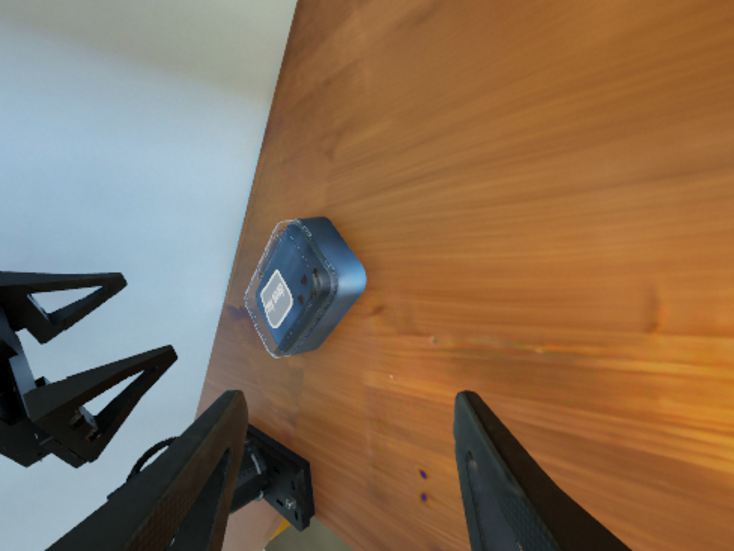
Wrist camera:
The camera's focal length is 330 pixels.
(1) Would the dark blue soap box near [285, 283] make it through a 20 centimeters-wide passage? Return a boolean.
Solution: True
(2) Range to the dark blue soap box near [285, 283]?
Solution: 27.8 centimeters, roughly.
